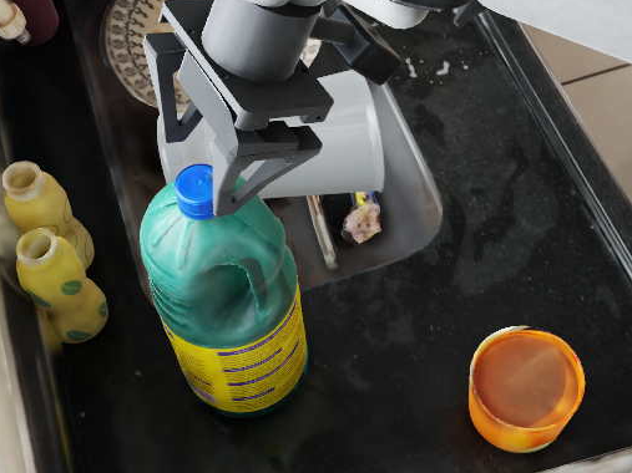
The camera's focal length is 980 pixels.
Input: When you look at this photo, can you tell me which of the two, the utensil handle at 318,213 or the orange cup at 520,381, is positioned farther away from the camera that took it?
Output: The utensil handle
Input: Let me know whether the spot at pixel 398,202 is farther from the camera than 50 cm.
Output: Yes
Input: camera distance: the spot at pixel 232,342 less than the spot at pixel 426,111?
Output: Yes
Input: Which is nearest the camera out of the spot at pixel 418,366 and the spot at pixel 119,91?
Output: The spot at pixel 418,366
Input: what is distance of the yellow leaf print bottle at 44,268 to the camera
Roughly is fine.
Output: Approx. 80 cm
